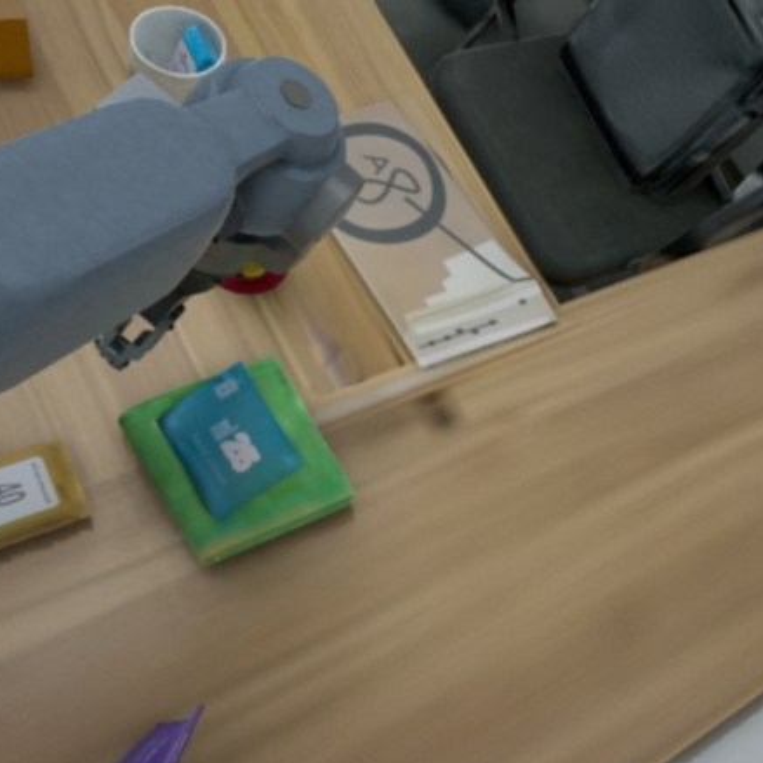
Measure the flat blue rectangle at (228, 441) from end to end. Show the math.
True size ≈ 11.2 cm
Edges: (196, 389), (260, 493)
Apparent size = sqrt((260 - 196)^2 + (493 - 389)^2) = 122 px
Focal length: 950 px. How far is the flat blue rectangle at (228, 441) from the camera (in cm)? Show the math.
Distance from the camera = focal length * true size / apparent size = 950 * 11.2 / 122 = 87.2 cm
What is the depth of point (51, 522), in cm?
77.1
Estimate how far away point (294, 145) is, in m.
0.506
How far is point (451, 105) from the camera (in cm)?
160.1
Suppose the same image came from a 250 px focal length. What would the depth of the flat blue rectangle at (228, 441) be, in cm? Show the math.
Distance from the camera = focal length * true size / apparent size = 250 * 11.2 / 122 = 23.0 cm
